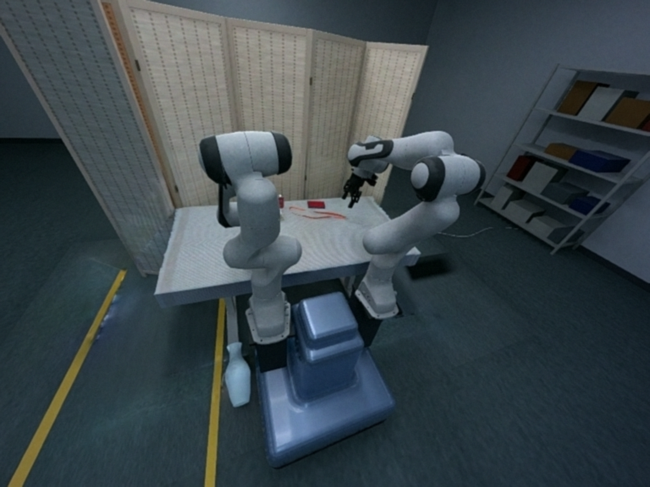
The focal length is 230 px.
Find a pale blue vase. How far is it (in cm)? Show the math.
Pixel: (234, 374)
Opposite edges: (225, 374), (250, 374)
Span in the image = 250 - 225 = 25 px
Real span ~ 14.0 cm
Depth = focal length * real span / span in the image = 230 * 14.0 / 25 = 128.8 cm
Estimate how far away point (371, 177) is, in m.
1.104
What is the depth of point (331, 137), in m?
1.821
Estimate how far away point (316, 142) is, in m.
1.726
